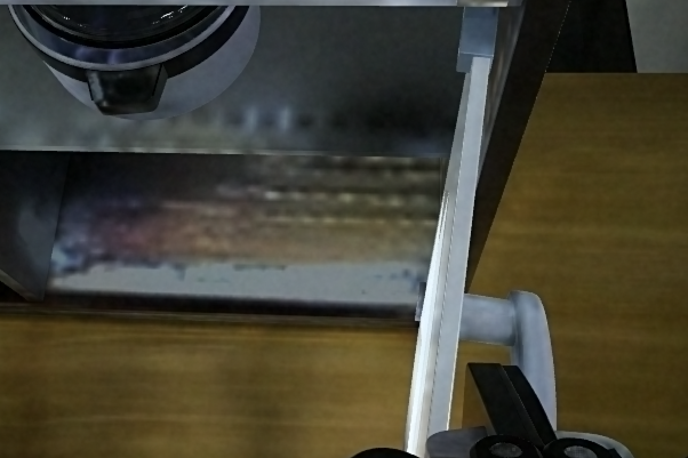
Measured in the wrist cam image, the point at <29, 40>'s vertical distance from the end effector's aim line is 8cm up.
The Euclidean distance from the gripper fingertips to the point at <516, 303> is 7cm.
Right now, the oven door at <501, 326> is 7cm from the gripper tips.
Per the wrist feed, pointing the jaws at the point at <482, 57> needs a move up.
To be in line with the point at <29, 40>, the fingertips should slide 18cm left.
